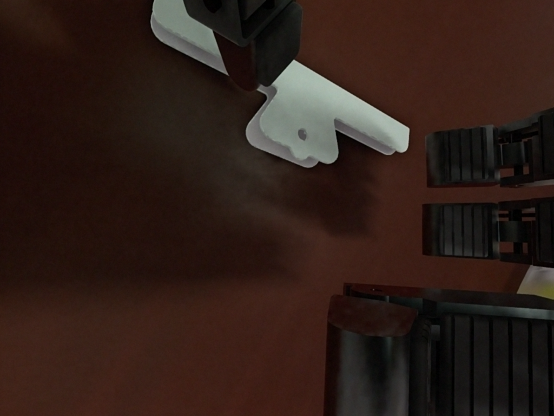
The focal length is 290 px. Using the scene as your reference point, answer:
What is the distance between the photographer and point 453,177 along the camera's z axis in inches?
4.66

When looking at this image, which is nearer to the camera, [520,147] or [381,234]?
[520,147]

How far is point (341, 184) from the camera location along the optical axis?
176mm

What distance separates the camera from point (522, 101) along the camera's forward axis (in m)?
0.239

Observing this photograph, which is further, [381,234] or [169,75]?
[381,234]

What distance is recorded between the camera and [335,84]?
0.511 feet

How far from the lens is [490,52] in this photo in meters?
0.214

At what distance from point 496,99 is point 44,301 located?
308 mm

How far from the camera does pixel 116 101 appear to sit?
12.1cm

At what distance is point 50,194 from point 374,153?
16.7cm

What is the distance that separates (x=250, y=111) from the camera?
145 mm

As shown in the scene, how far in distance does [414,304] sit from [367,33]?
0.522ft

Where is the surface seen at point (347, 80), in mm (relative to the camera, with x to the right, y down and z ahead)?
(40, -72, 166)

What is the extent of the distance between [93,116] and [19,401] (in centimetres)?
12.3

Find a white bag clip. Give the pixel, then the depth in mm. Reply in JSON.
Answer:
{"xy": [299, 106], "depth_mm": 142}

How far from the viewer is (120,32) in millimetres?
118

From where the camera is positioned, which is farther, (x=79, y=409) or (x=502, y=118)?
(x=502, y=118)

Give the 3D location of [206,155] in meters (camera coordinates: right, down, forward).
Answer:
(-0.034, -0.025, 0.140)
